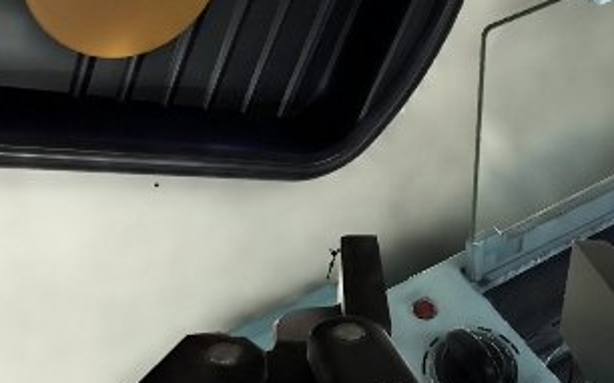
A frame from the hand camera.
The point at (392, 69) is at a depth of 325 millimeters.
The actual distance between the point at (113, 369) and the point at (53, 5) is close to 195 millimeters.
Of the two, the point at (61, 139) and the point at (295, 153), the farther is the point at (295, 153).
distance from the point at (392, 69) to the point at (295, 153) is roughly 50 millimeters
